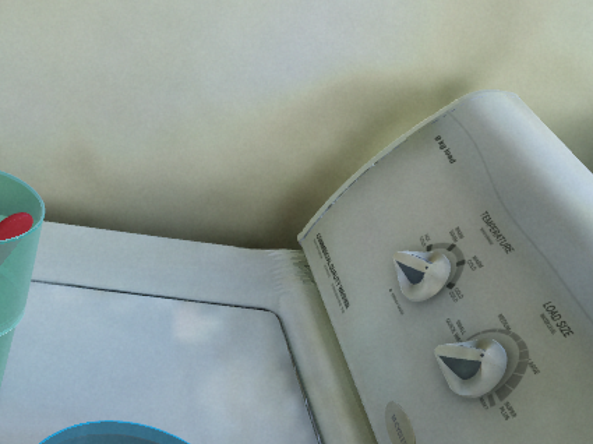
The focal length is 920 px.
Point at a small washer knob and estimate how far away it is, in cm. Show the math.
Location: (461, 376)
Edges: (443, 373), (506, 363)
Apparent size = sqrt((506 - 443)^2 + (373 - 363)^2) = 64 px
Real size ≈ 3.7 cm
Depth = focal length * real size / apparent size = 920 * 3.7 / 64 = 53.2 cm
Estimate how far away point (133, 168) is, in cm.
81.5
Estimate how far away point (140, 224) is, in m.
0.849
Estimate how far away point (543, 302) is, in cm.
55.1
